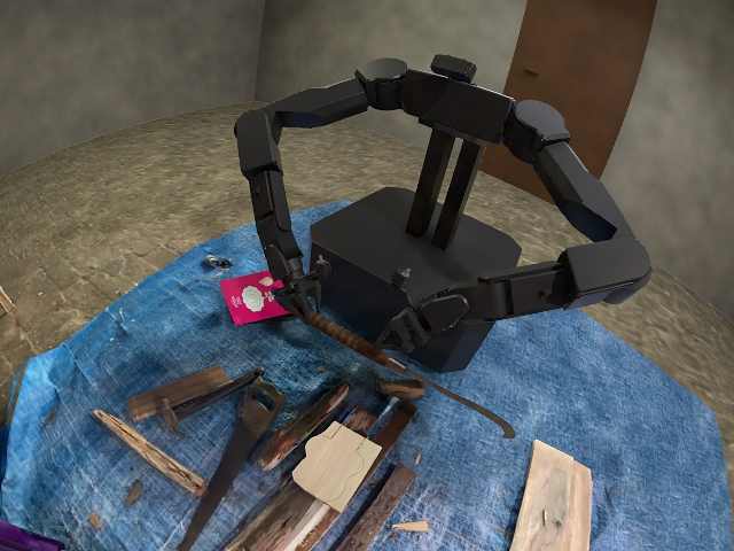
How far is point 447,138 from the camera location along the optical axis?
2.680 ft

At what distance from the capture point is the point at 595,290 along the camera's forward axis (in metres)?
0.425

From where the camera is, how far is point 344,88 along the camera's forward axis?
0.711 m

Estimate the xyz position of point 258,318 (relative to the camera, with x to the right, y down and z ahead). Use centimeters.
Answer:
(-30.3, 12.0, 86.5)

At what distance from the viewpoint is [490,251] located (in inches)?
41.22

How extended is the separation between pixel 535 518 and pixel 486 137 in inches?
36.39

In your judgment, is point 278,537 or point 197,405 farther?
point 197,405

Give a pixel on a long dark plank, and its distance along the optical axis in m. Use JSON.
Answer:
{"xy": [399, 481], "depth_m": 0.631}

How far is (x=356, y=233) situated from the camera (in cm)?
98.0

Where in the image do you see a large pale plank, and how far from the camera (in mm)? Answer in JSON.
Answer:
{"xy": [538, 536], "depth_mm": 521}

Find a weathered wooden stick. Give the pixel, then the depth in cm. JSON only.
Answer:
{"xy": [168, 463], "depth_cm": 54.2}

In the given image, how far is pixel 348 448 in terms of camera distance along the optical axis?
0.644m

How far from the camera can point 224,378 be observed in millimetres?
760

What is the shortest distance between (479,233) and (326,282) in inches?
23.41

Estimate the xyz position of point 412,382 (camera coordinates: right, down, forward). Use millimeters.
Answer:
(119, 281, 812)

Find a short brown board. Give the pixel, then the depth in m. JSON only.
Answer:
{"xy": [200, 380], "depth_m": 0.736}

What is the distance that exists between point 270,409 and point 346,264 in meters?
0.429

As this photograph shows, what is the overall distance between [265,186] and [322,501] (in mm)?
687

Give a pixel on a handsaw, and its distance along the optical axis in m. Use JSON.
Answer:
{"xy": [231, 463], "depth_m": 0.600}

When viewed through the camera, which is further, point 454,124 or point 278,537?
point 454,124

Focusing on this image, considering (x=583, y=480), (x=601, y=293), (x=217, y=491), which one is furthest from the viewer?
(x=583, y=480)

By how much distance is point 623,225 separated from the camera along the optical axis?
45.5cm

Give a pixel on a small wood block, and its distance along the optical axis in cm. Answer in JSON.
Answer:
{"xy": [407, 392], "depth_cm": 78.5}
